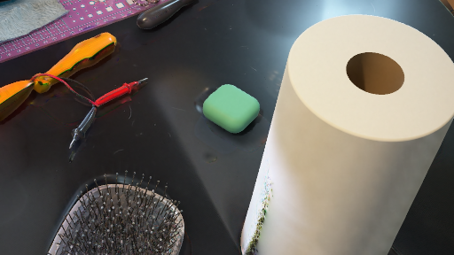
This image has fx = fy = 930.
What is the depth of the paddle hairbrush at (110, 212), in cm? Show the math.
Physical size ~ 9.9 cm
Endpoints: (67, 212), (180, 212)
Size in pixels = 180 - 67 = 113 px
Distance = focal length * physical size / size in pixels = 930 * 9.9 / 113 = 81.5 cm
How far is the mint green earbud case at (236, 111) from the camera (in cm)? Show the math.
Physical size ~ 4.8 cm
Endpoints: (210, 95), (252, 121)
Size in pixels = sqrt((252 - 210)**2 + (121 - 95)**2) = 49 px
Distance = focal length * physical size / size in pixels = 930 * 4.8 / 49 = 91.1 cm
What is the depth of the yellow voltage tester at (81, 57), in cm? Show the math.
Physical size ~ 2.5 cm
Endpoints: (74, 46), (88, 67)
Size in pixels = sqrt((88 - 74)**2 + (67 - 46)**2) = 25 px
Distance = focal length * physical size / size in pixels = 930 * 2.5 / 25 = 93.0 cm
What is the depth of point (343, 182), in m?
0.656
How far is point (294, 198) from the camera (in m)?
0.695
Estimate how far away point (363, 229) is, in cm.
69.9
